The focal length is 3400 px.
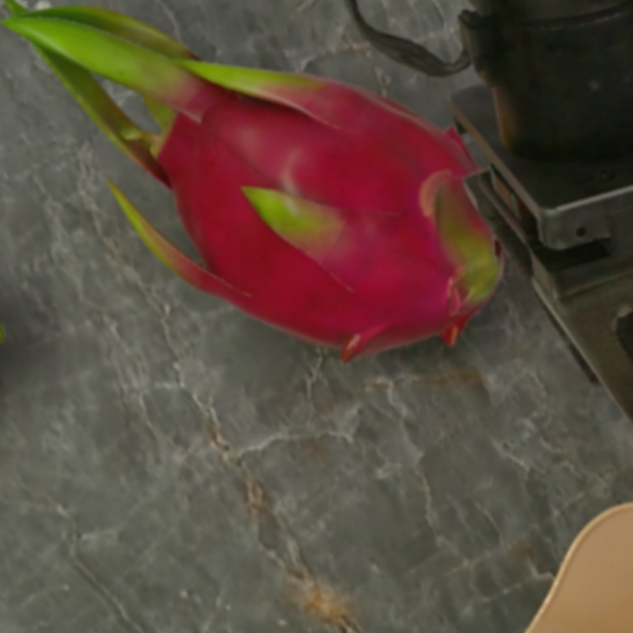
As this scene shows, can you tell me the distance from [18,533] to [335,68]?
0.710ft

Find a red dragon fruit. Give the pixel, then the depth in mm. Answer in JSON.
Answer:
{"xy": [346, 198], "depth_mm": 1123}

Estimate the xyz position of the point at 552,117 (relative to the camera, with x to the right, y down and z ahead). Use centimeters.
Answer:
(7.0, -5.9, 100.3)

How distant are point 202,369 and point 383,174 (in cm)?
10.5

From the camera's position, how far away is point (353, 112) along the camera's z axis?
3.731ft

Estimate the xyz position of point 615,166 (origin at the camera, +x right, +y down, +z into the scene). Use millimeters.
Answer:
(88, -44, 1001)

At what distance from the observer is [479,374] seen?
3.880 feet

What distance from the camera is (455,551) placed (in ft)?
3.773

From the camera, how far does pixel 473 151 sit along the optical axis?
1225 mm

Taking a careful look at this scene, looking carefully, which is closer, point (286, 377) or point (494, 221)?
point (494, 221)

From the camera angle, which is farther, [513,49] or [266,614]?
[266,614]

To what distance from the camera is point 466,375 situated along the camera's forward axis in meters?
1.182

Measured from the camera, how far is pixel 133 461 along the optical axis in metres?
1.161

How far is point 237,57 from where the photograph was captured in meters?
1.240

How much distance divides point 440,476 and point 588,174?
7.63 inches

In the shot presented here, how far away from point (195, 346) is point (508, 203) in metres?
0.192

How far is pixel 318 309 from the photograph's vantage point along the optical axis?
3.747 ft

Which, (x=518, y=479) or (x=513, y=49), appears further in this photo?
(x=518, y=479)
